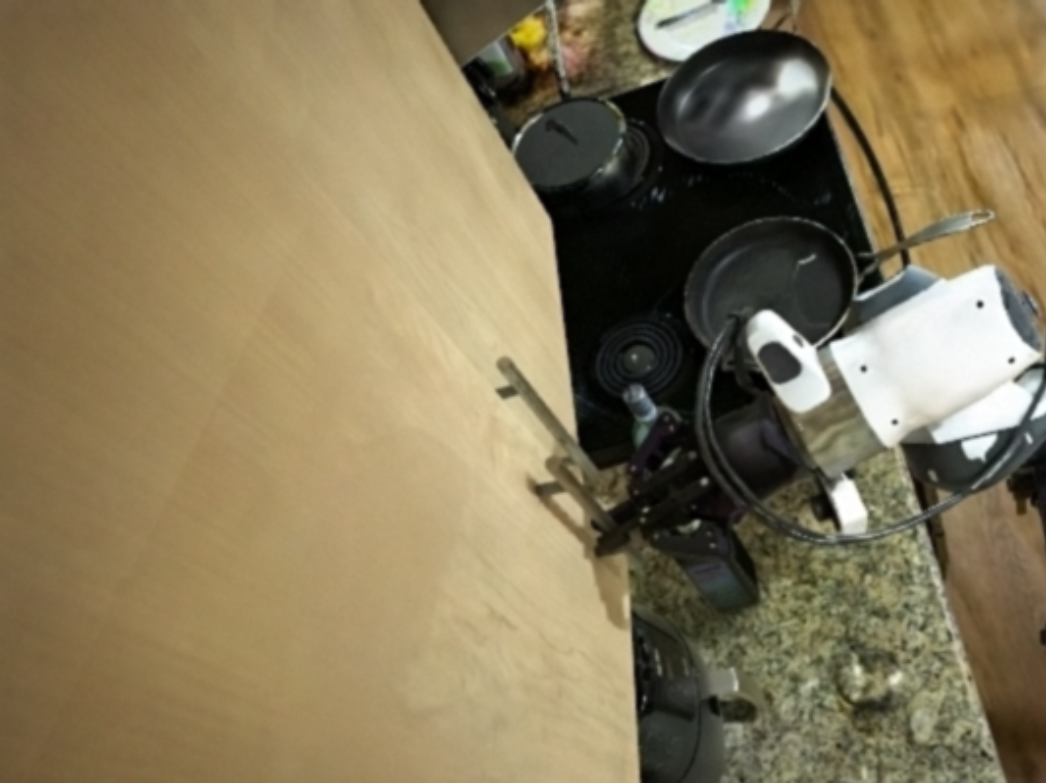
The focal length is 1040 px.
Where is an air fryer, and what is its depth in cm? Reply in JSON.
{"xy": [705, 772], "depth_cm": 129.1}
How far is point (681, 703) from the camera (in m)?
1.227
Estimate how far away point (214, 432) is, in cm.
41.0
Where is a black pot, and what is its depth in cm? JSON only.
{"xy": [560, 201], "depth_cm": 183.6}
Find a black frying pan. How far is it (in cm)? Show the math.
Position in the image: (789, 85)
Opposite edges: (665, 141), (825, 57)
Size in pixels = sqrt((825 - 665)^2 + (141 - 57)^2) = 181 px
Physical size: about 31.5 cm
Depth = focal length * physical size / size in pixels = 1040 * 31.5 / 181 = 181.0 cm
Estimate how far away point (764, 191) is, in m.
1.794
